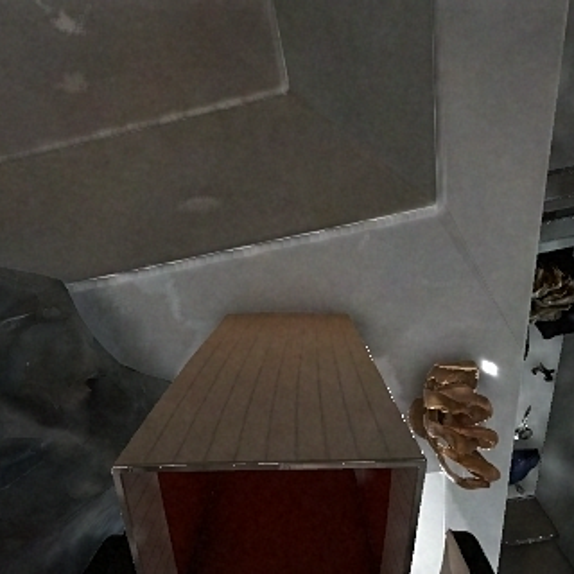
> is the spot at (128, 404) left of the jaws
yep
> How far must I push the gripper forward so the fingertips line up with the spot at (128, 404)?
53 millimetres
